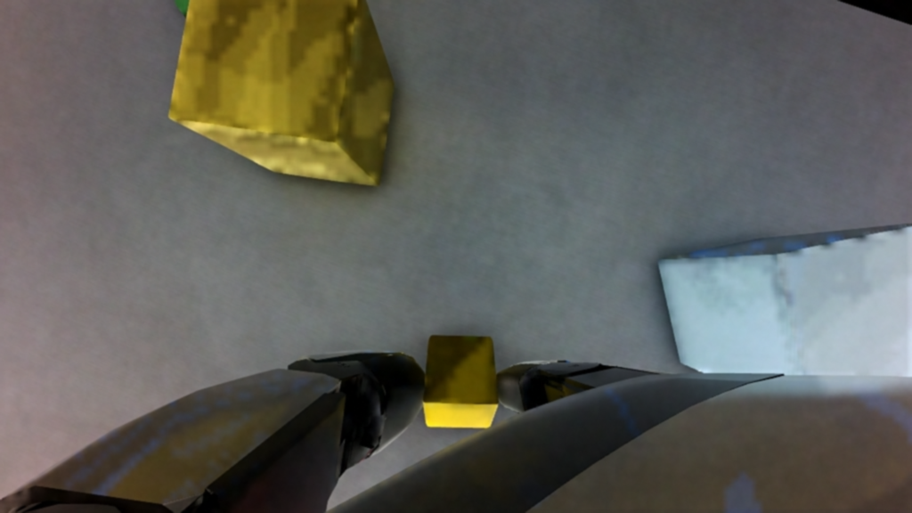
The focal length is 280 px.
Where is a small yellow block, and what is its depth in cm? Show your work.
Location: (461, 394)
Edges: (460, 335), (460, 427)
Size in pixels = 427 − 335 = 92 px
Real size ≈ 3.8 cm
Distance = focal length × real size / size in pixels = 280 × 3.8 / 92 = 11.6 cm
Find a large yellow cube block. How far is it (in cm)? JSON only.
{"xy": [263, 80], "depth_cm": 10.0}
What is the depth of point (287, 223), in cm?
15.8
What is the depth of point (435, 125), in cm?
16.0
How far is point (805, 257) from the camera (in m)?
0.098
